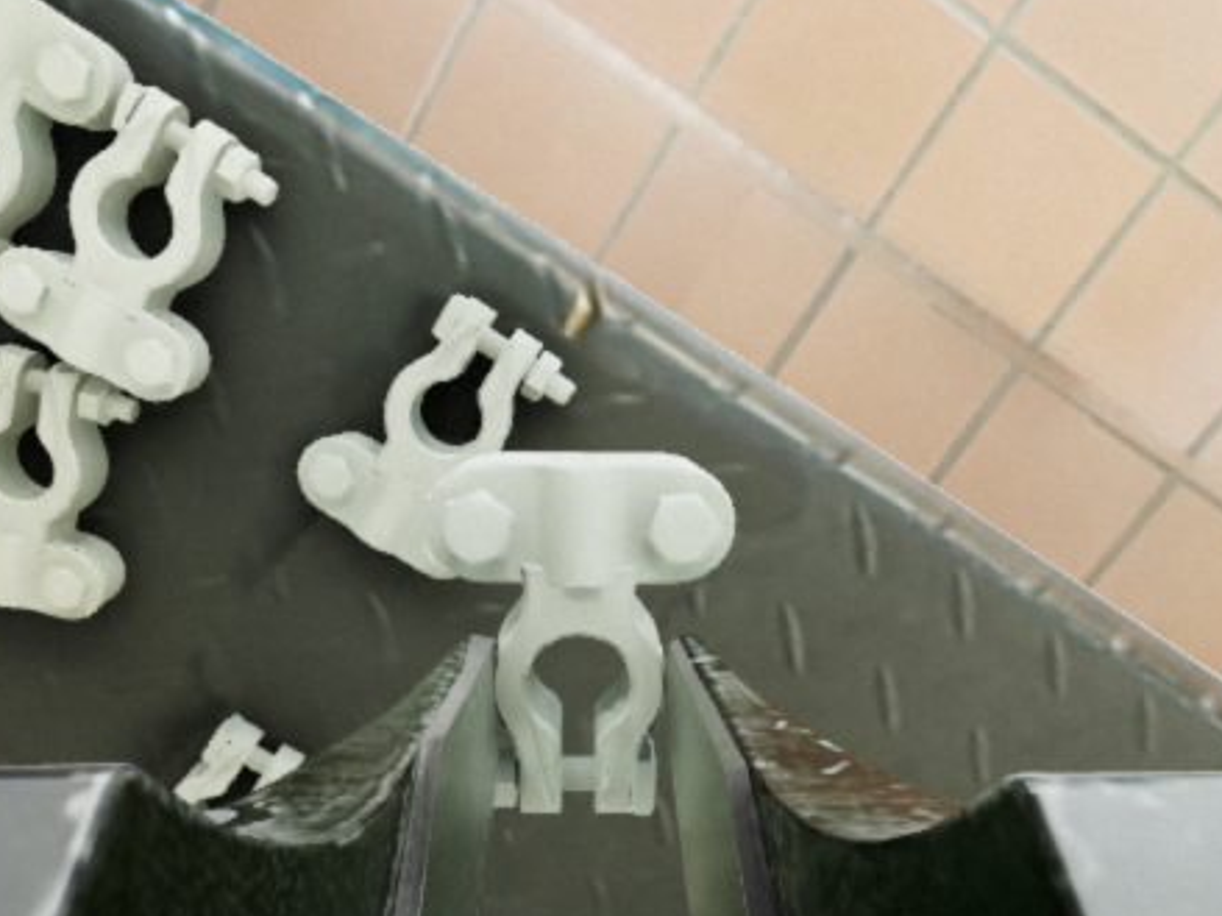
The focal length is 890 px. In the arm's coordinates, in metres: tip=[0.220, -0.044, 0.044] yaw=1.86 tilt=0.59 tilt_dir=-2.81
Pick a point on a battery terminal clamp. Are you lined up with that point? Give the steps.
Battery terminal clamp: pixel (4, 79)
Where the gripper would land: (584, 508)
Gap right in the picture ≈ -0.121 m
Gap up in the picture ≈ 0.094 m
Picture right, in the arm's axes = (cos(yaw), sin(yaw)) = (cos(1.86), sin(1.86)) = (-0.285, 0.958)
Picture up, in the arm's axes = (-sin(yaw), cos(yaw)) = (-0.958, -0.285)
Move = gap right × picture right + gap up × picture up = -0.121 × (-0.285, 0.958) + 0.094 × (-0.958, -0.285) = (-0.056, -0.143) m
Target = tip + move = (0.220, -0.044) + (-0.056, -0.143) = (0.164, -0.187) m
Length of the move = √((-0.056)² + (-0.143)²) = 0.154 m
Lined up (within 0.02 m)? 0.154 ≥ 0.02, so no
